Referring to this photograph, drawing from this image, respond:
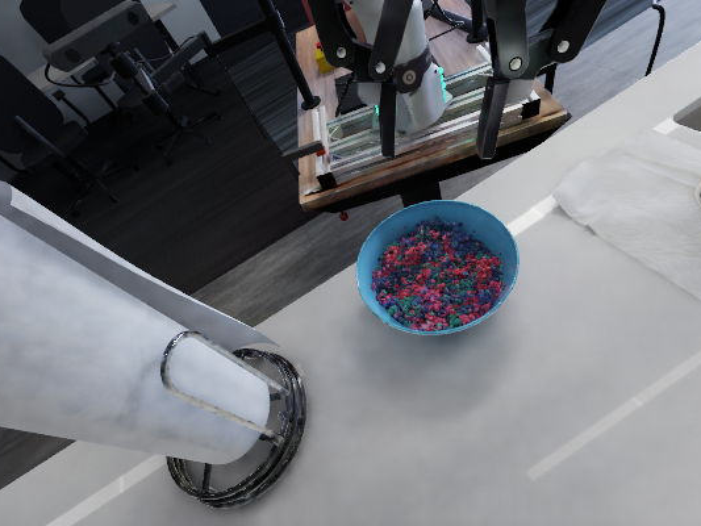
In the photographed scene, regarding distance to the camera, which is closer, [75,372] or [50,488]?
[75,372]

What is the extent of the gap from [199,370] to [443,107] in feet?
2.340

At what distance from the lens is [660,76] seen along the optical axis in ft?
1.642

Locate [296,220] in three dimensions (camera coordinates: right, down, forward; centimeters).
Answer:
(-30.1, -24.1, 194.3)

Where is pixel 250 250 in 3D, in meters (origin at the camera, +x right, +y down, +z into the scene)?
(-0.553, -0.069, 1.926)

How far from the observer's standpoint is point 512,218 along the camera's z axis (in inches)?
17.57

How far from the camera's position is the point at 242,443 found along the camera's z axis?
333 mm

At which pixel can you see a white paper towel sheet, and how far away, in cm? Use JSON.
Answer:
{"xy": [646, 196], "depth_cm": 39.8}

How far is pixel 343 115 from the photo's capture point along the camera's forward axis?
0.910 m

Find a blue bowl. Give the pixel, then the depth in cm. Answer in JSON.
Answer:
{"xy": [509, 253], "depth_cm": 36.0}

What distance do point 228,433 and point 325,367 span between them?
134 millimetres

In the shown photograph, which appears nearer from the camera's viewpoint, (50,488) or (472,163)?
(50,488)

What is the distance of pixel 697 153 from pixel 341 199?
0.612m

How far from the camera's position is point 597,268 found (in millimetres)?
372

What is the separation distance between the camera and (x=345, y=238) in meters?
1.734

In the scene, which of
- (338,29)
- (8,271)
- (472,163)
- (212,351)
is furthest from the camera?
(472,163)

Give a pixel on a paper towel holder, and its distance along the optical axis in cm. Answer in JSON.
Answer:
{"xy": [178, 470], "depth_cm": 38.4}

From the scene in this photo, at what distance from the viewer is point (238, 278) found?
5.998 ft

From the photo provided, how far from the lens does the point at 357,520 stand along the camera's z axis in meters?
0.317

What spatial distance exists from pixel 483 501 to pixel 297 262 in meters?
1.520
